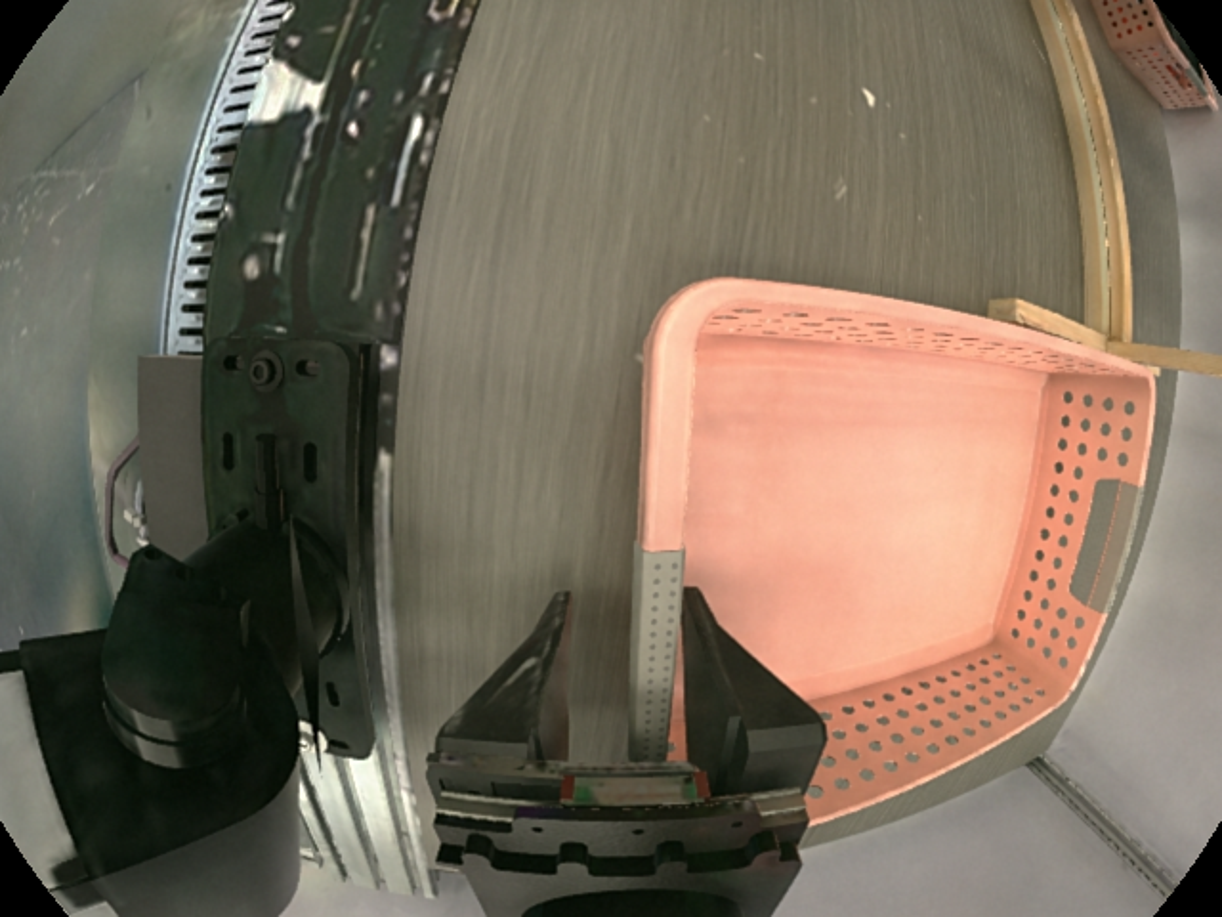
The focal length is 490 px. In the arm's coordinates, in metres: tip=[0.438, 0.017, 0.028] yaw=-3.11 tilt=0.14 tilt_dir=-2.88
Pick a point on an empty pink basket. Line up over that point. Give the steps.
Empty pink basket: at (930, 440)
Where the gripper would land: (610, 573)
Error right in the image: about 0.170 m
Error up in the image: about 0.056 m
Image right, in the arm's axes = (cos(yaw), sin(yaw)) = (cos(-3.11), sin(-3.11)) = (-1.000, -0.032)
Image up, in the arm's axes = (-sin(yaw), cos(yaw)) = (0.032, -1.000)
Move = error right * image right + error up * image up = 0.170 * (-1.000, -0.032) + 0.056 * (0.032, -1.000) = (-0.168, -0.061) m
New position = tip + move = (0.438, 0.017) + (-0.168, -0.061) = (0.270, -0.044) m
Distance to move = sqrt((-0.168)^2 + (-0.061)^2) = 0.179 m
Lined up already (within 0.02 m)? 0.179 >= 0.02, so no
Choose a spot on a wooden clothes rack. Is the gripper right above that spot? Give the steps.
Wooden clothes rack: at (1102, 264)
Where the gripper would land: (610, 573)
Error right in the image: about 0.348 m
Error up in the image: about 0.184 m
Image right, in the arm's axes = (cos(yaw), sin(yaw)) = (cos(-3.11), sin(-3.11)) = (-1.000, -0.032)
Image up, in the arm's axes = (-sin(yaw), cos(yaw)) = (0.032, -1.000)
Move = error right * image right + error up * image up = 0.348 * (-1.000, -0.032) + 0.184 * (0.032, -1.000) = (-0.342, -0.195) m
New position = tip + move = (0.438, 0.017) + (-0.342, -0.195) = (0.096, -0.178) m
Distance to move = sqrt((-0.342)^2 + (-0.195)^2) = 0.394 m
Lined up (within 0.02 m)? 0.394 >= 0.02, so no
